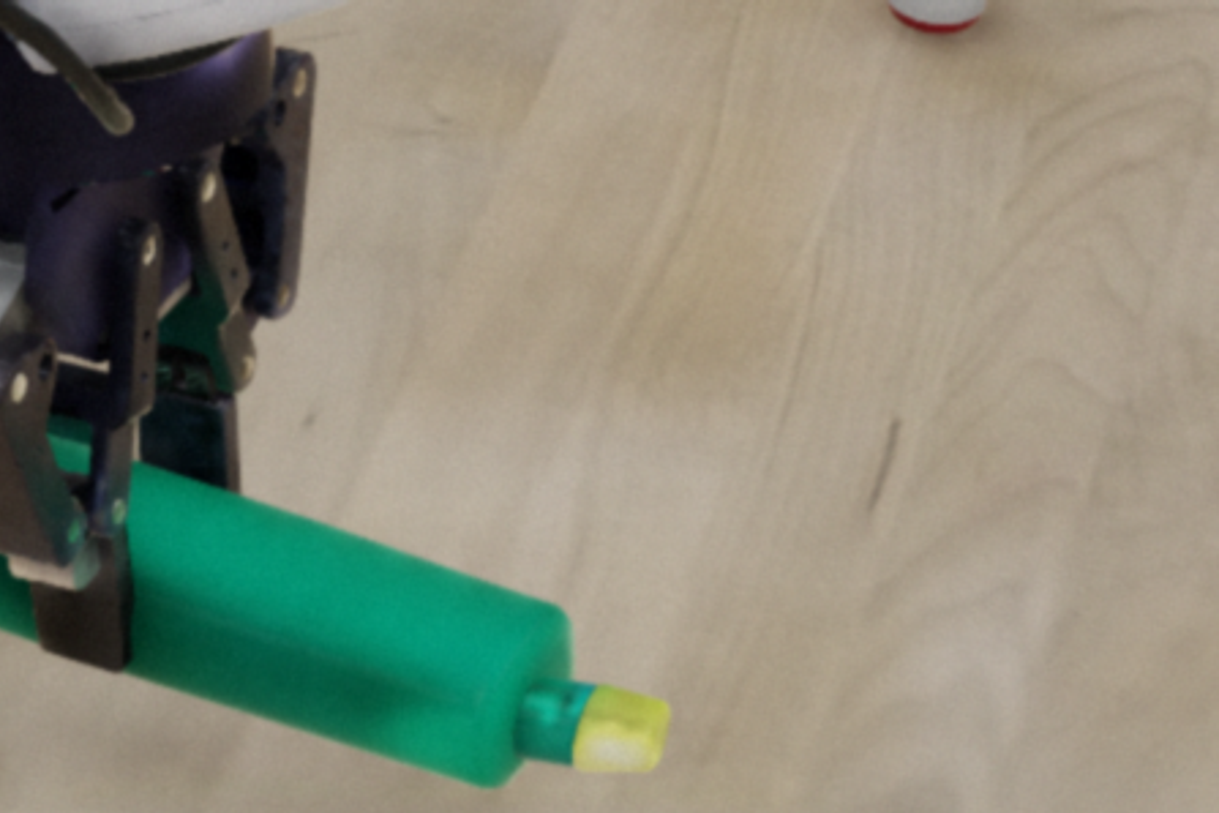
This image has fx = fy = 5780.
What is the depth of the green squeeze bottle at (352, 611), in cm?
126.3
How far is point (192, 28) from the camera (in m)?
1.058
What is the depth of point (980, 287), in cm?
145.2
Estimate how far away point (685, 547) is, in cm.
136.5
